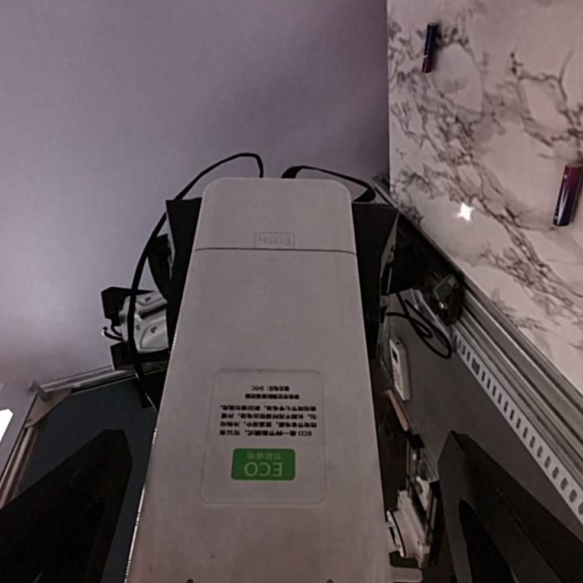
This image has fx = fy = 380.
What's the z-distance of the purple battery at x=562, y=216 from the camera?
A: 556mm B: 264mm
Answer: B
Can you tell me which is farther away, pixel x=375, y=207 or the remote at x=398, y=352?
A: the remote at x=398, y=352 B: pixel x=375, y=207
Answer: A
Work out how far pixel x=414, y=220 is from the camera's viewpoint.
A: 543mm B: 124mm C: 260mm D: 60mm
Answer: A
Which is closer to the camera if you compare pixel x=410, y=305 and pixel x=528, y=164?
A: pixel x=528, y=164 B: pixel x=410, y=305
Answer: A
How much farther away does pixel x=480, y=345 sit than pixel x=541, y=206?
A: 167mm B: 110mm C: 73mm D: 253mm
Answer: A
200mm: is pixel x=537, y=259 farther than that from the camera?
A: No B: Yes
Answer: B
